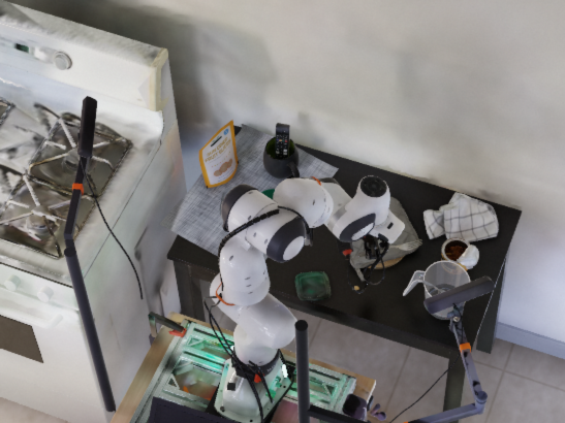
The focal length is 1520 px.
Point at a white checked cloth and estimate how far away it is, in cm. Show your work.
Position in the image: (476, 222)
Edges: (423, 214), (497, 220)
Apparent size = sqrt((497 - 423)**2 + (220 - 214)**2) = 74 px
Real size ~ 21.2 cm
Depth = focal length * real size / apparent size = 1520 * 21.2 / 74 = 435.5 cm
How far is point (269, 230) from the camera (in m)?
3.465
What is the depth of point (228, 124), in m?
4.328
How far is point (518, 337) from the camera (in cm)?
495.6
